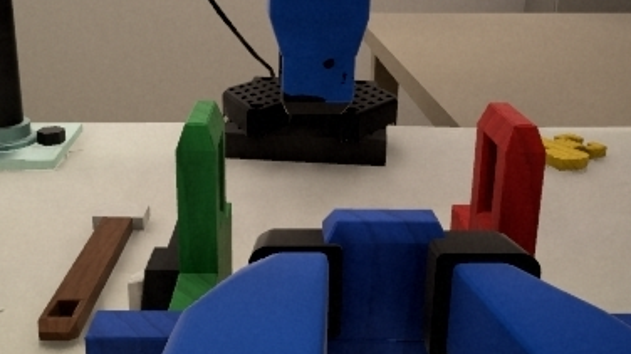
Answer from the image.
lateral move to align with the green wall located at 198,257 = 0.8 inches to the left.
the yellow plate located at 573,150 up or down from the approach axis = Down.
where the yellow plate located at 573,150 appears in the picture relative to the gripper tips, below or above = Above.
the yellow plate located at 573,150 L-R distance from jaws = 6.8 inches to the right.
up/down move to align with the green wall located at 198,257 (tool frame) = 0.5 inches down.
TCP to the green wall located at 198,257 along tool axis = 1.1 inches.
